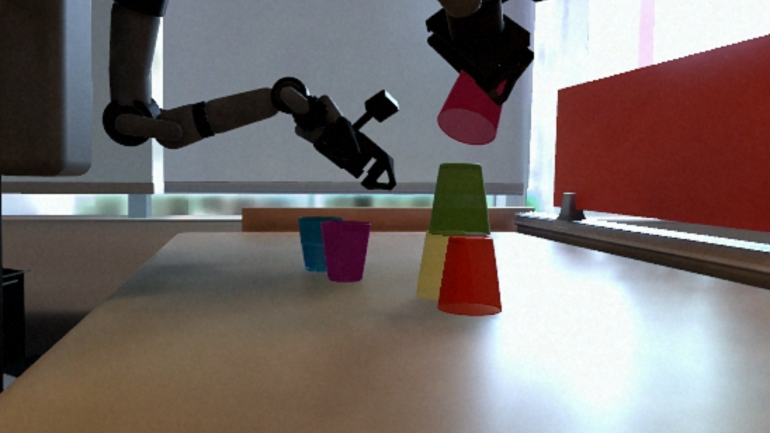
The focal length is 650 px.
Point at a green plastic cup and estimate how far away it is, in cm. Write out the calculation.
Position in the image: (455, 184)
Opposite edges: (459, 163), (459, 236)
Size in the image = 236 - 163 = 73 px
True size: about 8.8 cm
Distance from the camera = focal length * true size / size in the image = 650 * 8.8 / 73 = 78.4 cm
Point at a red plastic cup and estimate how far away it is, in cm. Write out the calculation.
Position in the image: (465, 266)
Opposite edges: (469, 236), (469, 315)
Size in the image = 315 - 236 = 79 px
True size: about 9.1 cm
Distance from the camera = focal length * true size / size in the image = 650 * 9.1 / 79 = 74.9 cm
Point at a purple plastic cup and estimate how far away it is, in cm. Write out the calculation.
Position in the image: (347, 235)
Opposite edges: (324, 251), (366, 251)
Size in the image = 366 - 324 = 42 px
True size: about 6.2 cm
Distance from the camera = focal length * true size / size in the image = 650 * 6.2 / 42 = 96.0 cm
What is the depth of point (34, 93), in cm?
79.6
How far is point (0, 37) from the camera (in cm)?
78.7
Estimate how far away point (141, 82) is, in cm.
111.1
